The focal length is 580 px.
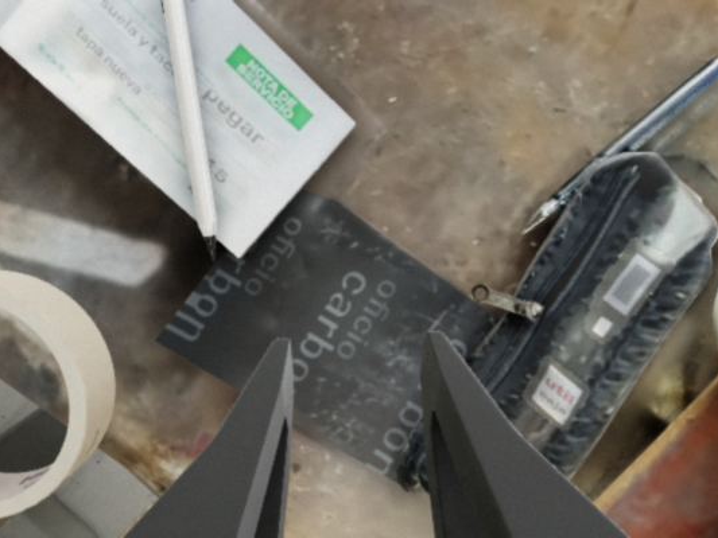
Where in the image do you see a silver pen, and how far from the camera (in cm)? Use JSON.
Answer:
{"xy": [651, 121], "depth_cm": 29.4}

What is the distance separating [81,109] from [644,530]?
1.163 ft

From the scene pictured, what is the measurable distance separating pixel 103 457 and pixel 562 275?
1.207 m

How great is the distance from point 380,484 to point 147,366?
144 mm

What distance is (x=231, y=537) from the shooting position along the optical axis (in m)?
0.066

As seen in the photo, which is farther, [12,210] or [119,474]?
[119,474]

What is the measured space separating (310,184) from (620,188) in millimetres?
152

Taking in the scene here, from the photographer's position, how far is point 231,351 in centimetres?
31.0

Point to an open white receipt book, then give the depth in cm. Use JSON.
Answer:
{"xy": [259, 92], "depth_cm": 28.3}

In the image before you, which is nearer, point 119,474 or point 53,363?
point 53,363

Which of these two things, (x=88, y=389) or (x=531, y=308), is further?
(x=531, y=308)

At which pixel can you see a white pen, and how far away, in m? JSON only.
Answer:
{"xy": [206, 221], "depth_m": 0.279}

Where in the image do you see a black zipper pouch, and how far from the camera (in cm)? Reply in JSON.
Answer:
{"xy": [623, 316], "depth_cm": 28.0}

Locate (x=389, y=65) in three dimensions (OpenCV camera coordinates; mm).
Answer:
(16, -105, 297)

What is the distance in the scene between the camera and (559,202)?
0.973ft

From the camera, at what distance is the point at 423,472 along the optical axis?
0.289 m

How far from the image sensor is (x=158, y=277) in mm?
305

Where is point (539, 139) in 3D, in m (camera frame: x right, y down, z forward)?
(0.094, -0.068, 0.305)

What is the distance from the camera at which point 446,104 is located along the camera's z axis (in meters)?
0.301

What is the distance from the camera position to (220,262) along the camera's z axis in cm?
30.5

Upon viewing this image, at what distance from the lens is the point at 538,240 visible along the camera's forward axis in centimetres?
31.0
